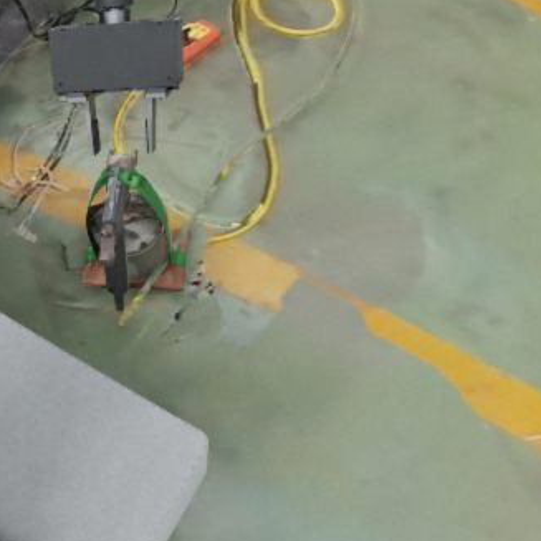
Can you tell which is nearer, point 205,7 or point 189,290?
point 189,290

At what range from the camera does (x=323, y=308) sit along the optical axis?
94.0 cm

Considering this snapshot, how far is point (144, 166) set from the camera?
101.7 cm

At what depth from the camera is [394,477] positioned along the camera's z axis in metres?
0.840

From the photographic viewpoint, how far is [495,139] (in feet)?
3.739

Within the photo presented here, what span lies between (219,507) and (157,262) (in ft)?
1.229

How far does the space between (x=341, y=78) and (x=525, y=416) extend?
2.356 ft

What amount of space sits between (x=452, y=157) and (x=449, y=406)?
0.481 m

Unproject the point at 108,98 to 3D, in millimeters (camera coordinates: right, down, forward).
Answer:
(-298, -332, 1075)

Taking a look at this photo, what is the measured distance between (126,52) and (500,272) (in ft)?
2.336

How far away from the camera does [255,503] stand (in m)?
0.803

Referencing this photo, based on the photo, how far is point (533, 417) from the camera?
0.905 meters

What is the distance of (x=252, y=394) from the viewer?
87.0 cm

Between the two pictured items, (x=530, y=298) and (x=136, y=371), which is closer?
(x=136, y=371)

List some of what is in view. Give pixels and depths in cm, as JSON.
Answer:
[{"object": "grey rounded container", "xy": [134, 250], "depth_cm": 80.9}]

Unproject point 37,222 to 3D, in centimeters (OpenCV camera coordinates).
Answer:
(-38.7, -9.1, 95.3)

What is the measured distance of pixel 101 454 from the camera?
1.684 feet

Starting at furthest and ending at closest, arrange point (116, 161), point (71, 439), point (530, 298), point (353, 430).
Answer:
point (530, 298)
point (353, 430)
point (116, 161)
point (71, 439)
